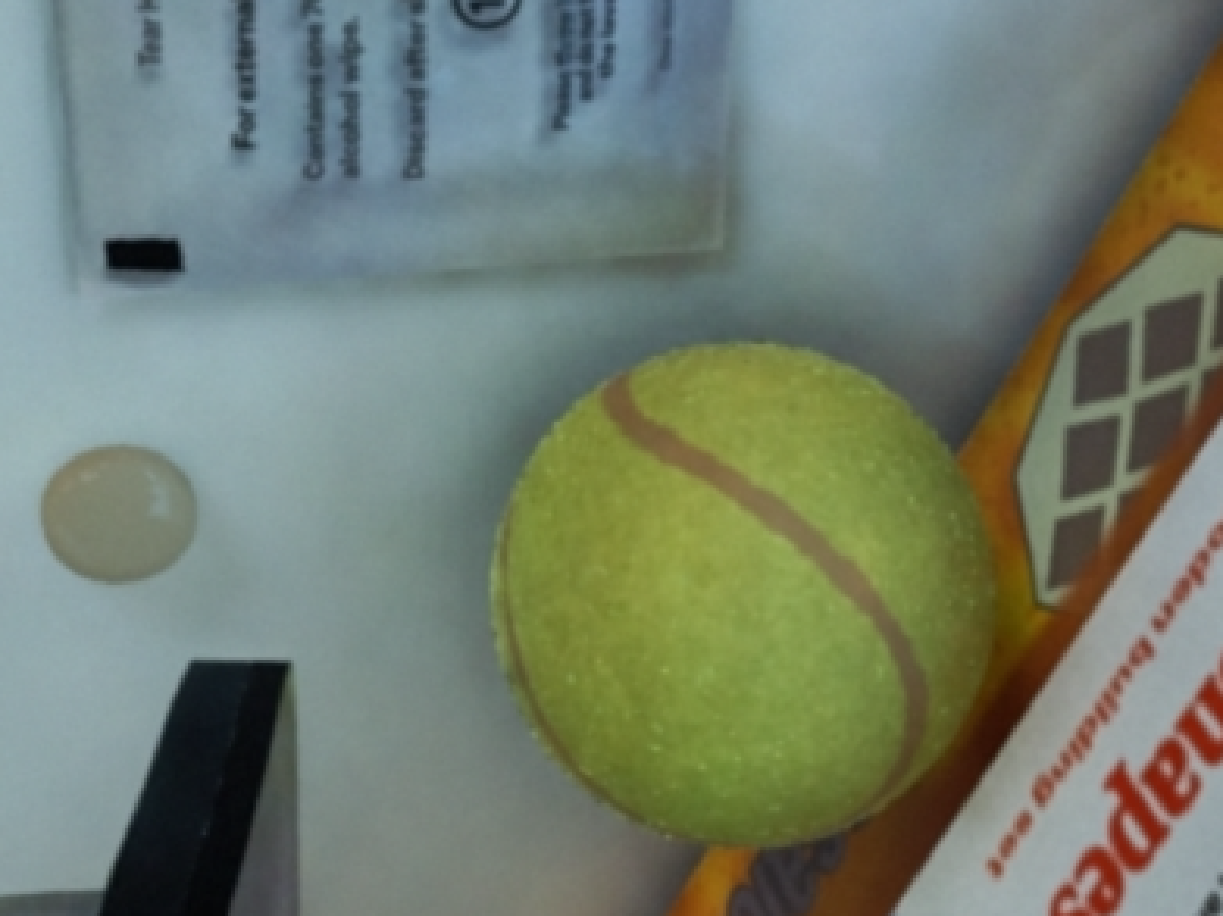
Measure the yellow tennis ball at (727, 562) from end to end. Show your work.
True size ~ 6.1 cm
Edge pixels: (630, 368), (856, 821)
Size in pixels = sqrt((856 - 630)**2 + (821 - 368)**2) = 506 px
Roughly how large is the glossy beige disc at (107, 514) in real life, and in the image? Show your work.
True size ~ 1.9 cm
Edge pixels: (41, 514), (197, 514)
Size in pixels = 197 - 41 = 156 px
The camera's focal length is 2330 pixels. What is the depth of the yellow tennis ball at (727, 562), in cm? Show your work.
Depth = focal length * true size / size in pixels = 2330 * 6.1 / 506 = 28.1 cm
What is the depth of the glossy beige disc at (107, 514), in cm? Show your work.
Depth = focal length * true size / size in pixels = 2330 * 1.9 / 156 = 28.4 cm
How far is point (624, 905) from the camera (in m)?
0.361
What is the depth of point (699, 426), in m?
0.270
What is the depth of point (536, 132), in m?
0.283
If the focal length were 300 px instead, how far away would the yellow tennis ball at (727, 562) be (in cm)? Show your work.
Depth = focal length * true size / size in pixels = 300 * 6.1 / 506 = 3.6 cm
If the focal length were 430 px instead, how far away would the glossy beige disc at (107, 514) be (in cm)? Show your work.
Depth = focal length * true size / size in pixels = 430 * 1.9 / 156 = 5.2 cm
